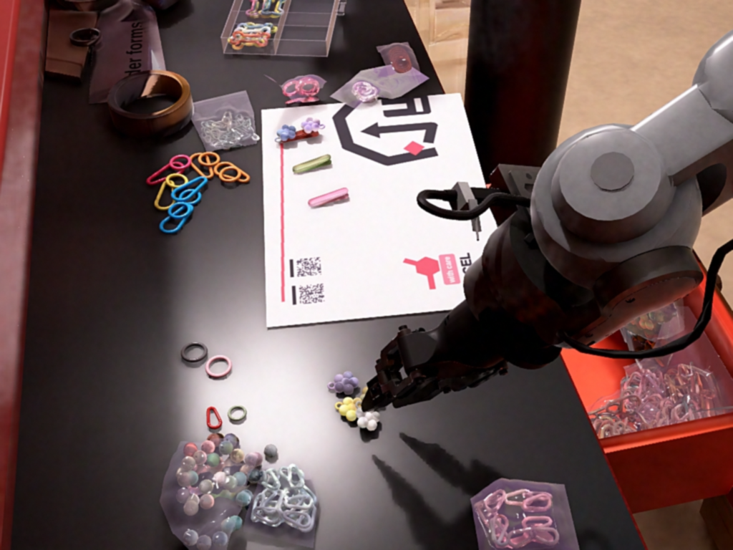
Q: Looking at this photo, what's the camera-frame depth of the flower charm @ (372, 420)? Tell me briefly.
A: Somewhere near 28.9 inches.
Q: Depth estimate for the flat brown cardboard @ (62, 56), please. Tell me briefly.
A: Depth: 43.5 inches.
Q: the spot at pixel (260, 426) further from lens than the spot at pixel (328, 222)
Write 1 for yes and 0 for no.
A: 0
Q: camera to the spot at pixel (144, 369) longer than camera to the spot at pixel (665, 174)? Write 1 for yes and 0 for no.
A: 1
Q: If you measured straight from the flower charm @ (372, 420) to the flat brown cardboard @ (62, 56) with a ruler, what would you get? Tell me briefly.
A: Roughly 26.4 inches.
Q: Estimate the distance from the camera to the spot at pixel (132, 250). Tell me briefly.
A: It's about 35.1 inches away.
